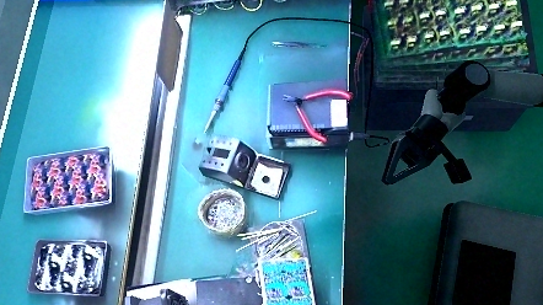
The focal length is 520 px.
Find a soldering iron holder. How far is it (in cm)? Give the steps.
Pixel: (234, 169)
Opposite edges: (205, 151), (286, 178)
Size in pixels = √((286 - 205)² + (178 - 151)²) = 85 px
True size ≈ 18.9 cm
Distance from the camera = focal length · true size / size in pixels = 520 · 18.9 / 85 = 115.6 cm
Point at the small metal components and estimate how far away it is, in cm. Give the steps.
Pixel: (74, 271)
Opposite edges: (70, 244), (70, 292)
Size in pixels = 292 - 244 = 48 px
True size ≈ 9.4 cm
Distance from the camera = focal length · true size / size in pixels = 520 · 9.4 / 48 = 101.8 cm
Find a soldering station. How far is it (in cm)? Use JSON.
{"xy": [284, 118], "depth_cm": 109.9}
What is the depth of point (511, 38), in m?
1.53
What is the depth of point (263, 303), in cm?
97.4
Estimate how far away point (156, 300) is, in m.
0.89
